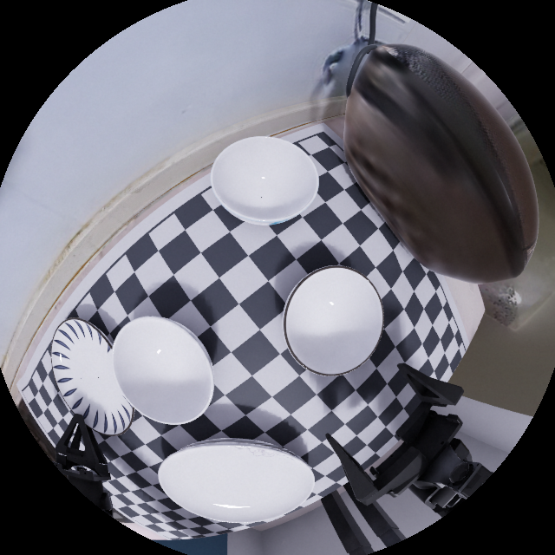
### I want the one farther from the camera, the white bowl at x=264, y=181 or the brown rice cooker at x=447, y=167. Format: JSON
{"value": "white bowl"}

### What is the distance between the camera and point x=231, y=444 (meters)? Format: JSON
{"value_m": 0.161}

### Is point x=398, y=221 out past 0.09 meters from the camera? Format: JSON
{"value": true}

